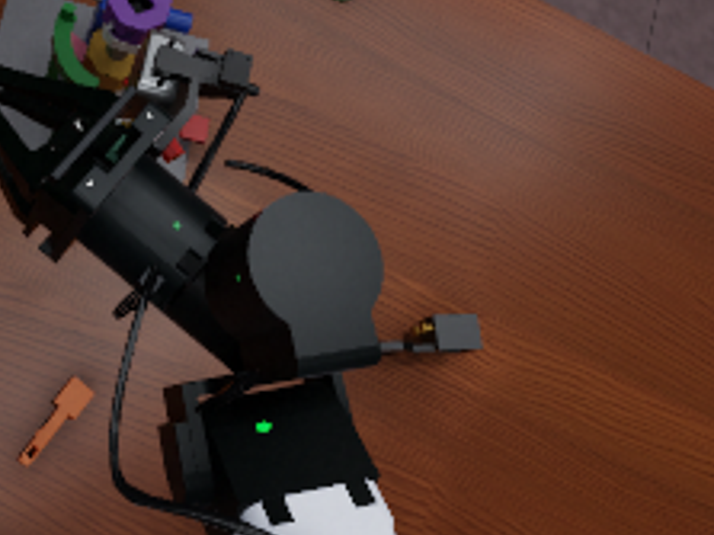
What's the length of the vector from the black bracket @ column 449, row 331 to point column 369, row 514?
0.419 meters

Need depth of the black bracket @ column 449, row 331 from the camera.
0.796 meters

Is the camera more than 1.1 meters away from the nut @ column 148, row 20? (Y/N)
N

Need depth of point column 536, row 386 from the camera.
0.889 meters

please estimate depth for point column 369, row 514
0.385 meters

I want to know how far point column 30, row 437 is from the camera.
0.661 meters

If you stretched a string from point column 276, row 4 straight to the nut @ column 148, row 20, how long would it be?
0.336 meters

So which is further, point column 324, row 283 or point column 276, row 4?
Point column 276, row 4

